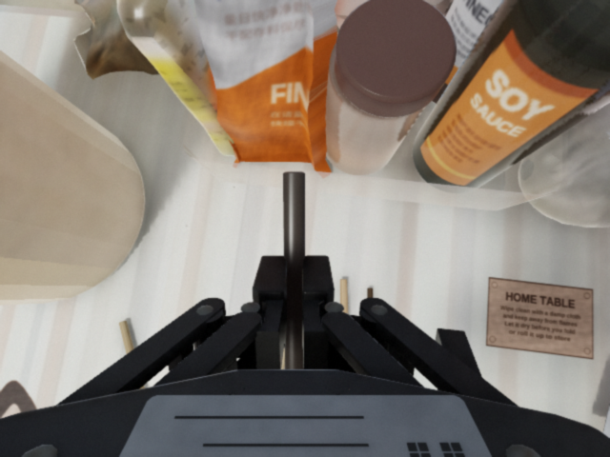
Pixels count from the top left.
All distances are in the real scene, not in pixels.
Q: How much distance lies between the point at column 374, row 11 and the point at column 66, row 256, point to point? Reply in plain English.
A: Straight line: 224 mm.
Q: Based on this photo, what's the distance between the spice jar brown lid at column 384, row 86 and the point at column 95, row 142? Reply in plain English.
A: Close to 189 mm.
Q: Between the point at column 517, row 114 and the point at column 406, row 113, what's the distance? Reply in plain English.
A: 50 mm or so.
